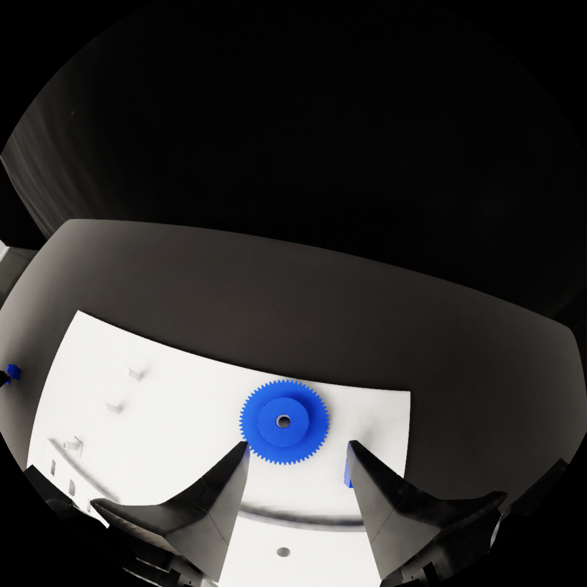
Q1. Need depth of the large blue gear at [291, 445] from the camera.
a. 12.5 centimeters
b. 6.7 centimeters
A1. a

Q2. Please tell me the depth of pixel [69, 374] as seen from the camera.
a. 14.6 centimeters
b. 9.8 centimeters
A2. a

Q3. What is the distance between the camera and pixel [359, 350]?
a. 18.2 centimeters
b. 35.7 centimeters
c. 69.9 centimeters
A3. a

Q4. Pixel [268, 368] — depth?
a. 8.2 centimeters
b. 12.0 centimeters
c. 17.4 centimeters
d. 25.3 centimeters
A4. c

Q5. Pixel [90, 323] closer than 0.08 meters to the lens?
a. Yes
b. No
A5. b

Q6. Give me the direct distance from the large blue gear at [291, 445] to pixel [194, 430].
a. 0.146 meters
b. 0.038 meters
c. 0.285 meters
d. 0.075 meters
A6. d

